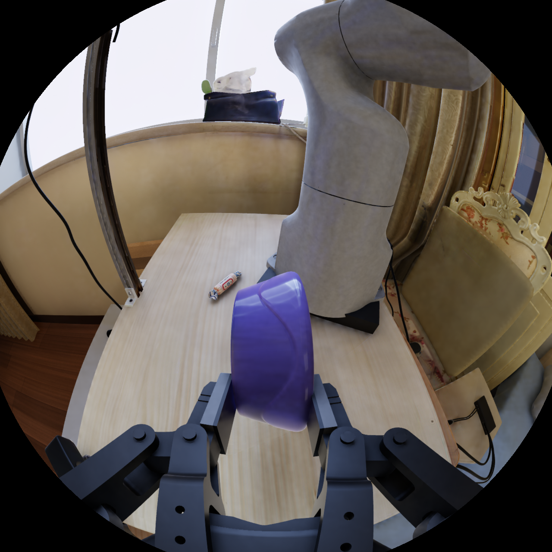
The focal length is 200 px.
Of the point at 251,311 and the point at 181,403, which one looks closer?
the point at 251,311

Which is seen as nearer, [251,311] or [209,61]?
[251,311]

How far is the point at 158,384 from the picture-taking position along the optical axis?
171mm

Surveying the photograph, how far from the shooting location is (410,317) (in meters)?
0.598

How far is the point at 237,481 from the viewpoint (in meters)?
0.109

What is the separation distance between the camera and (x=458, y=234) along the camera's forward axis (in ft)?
1.370

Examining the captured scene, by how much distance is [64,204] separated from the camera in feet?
1.602

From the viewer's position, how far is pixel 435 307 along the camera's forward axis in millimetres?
504

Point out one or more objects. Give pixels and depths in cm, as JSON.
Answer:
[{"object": "dark bag", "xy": [228, 100], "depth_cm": 45.8}, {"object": "candy", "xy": [227, 281], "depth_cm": 28.8}, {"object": "purple bowl", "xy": [280, 400], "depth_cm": 7.8}]

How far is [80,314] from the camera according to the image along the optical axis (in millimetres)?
853

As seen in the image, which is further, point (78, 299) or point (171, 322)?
point (78, 299)

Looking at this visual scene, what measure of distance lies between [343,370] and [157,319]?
0.792 feet

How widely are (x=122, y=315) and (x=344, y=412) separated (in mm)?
298

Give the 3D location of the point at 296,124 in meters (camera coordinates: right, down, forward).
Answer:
(0.078, -0.564, 0.614)

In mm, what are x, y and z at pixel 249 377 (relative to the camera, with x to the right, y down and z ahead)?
(-12, 45, 82)

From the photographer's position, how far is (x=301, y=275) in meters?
0.240

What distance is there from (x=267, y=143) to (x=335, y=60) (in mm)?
546

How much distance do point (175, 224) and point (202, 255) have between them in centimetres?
16.9
